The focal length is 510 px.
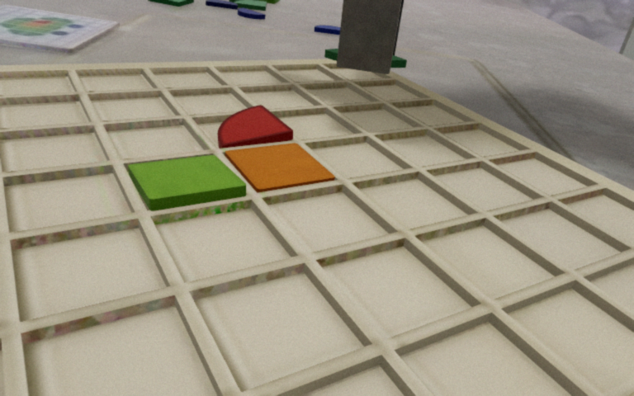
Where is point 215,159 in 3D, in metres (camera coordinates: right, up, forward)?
(-0.031, 0.012, 0.152)

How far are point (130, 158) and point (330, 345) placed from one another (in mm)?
86

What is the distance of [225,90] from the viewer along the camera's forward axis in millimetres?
214

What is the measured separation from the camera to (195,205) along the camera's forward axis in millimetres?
130

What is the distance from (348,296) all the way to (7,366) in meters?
0.064

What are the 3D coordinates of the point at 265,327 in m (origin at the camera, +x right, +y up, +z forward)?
(-0.010, -0.026, 0.100)

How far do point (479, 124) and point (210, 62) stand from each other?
0.420ft

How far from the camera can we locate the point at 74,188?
135 mm

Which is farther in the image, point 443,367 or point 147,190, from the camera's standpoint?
point 147,190

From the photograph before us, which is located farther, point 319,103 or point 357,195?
point 319,103

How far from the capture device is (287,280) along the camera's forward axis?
0.371ft

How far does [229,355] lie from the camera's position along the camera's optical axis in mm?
93

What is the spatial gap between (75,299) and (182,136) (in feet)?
0.273

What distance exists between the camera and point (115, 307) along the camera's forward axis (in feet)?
0.314

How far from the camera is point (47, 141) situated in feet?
0.513

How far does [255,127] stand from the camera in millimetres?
175

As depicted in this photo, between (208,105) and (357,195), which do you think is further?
(208,105)
